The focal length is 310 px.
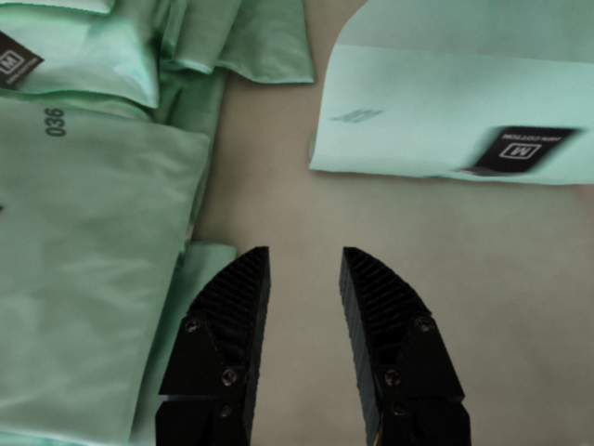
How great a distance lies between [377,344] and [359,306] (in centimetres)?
1.4

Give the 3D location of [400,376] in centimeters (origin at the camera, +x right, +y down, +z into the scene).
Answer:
(3.2, 4.7, 9.6)

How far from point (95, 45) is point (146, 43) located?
51 millimetres

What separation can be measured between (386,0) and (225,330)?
0.183 meters

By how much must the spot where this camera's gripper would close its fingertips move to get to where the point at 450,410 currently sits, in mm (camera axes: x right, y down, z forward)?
(39, 31, -68)

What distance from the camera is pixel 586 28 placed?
167mm

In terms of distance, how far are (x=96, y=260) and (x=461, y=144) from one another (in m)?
0.308

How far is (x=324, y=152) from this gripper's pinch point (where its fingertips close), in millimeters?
131

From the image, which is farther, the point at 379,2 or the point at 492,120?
the point at 492,120

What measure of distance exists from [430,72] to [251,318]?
16.5 centimetres

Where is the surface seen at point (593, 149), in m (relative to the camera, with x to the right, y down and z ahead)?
(0.214, -0.053, 0.227)

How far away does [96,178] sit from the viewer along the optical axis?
29.7cm

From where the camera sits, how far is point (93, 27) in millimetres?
325

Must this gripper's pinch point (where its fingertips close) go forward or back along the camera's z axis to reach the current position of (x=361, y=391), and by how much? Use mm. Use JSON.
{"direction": "back", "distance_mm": 42}

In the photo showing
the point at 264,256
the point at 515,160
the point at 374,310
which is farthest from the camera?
the point at 515,160

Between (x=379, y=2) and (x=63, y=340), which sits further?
(x=63, y=340)

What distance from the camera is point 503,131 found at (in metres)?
0.219

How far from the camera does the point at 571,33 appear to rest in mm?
165

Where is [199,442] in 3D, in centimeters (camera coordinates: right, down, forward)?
(-2.6, 5.8, 8.2)

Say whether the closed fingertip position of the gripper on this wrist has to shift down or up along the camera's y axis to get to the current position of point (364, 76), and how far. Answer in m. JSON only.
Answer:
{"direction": "up", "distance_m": 0.106}

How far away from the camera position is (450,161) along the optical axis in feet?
0.845

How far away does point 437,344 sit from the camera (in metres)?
0.104

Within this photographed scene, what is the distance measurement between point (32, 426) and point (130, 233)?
0.481 feet

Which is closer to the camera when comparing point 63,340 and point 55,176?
point 63,340

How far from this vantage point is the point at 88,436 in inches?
8.40

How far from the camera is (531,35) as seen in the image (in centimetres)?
16.6

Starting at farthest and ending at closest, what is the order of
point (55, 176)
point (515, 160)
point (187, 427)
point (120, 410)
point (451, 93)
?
point (55, 176) → point (515, 160) → point (120, 410) → point (451, 93) → point (187, 427)
